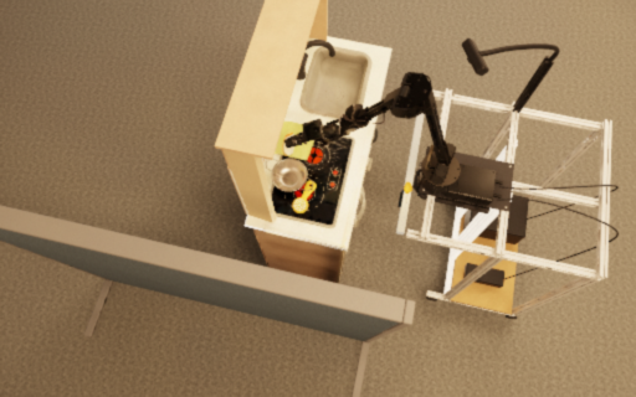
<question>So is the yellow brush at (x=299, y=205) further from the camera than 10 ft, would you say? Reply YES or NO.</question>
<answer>NO</answer>
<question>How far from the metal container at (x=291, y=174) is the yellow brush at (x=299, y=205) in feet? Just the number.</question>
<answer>0.3</answer>
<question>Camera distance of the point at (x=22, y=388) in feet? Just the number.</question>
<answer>6.1</answer>
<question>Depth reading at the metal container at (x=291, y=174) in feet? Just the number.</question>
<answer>4.6</answer>
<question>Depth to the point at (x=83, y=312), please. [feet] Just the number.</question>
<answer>6.4</answer>
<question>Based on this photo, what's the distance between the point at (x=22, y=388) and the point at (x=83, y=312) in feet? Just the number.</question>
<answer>1.1</answer>
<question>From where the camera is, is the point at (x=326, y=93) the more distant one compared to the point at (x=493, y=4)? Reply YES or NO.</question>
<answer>NO</answer>
